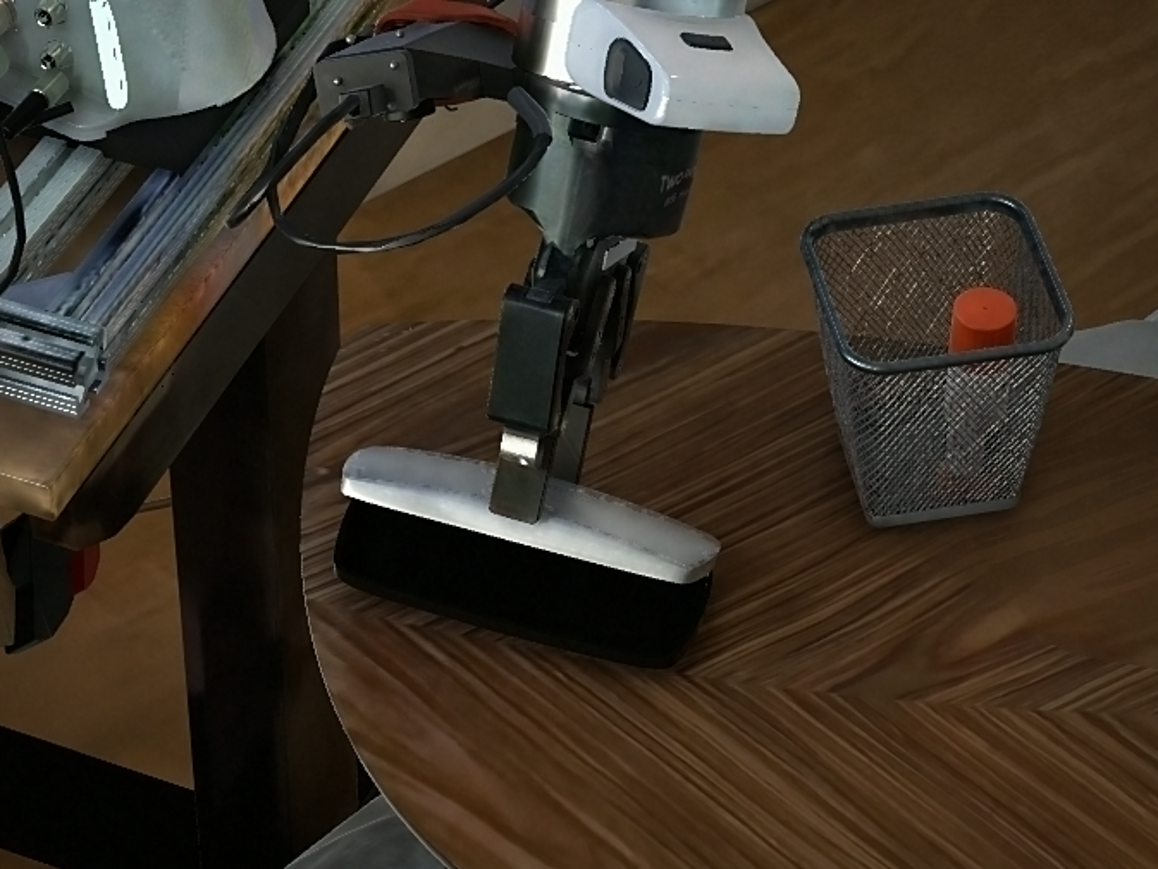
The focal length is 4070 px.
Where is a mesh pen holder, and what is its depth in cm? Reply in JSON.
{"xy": [895, 465], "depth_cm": 171.1}
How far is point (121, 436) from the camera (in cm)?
220.6
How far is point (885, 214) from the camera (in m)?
1.722
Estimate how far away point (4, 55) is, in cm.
227.3
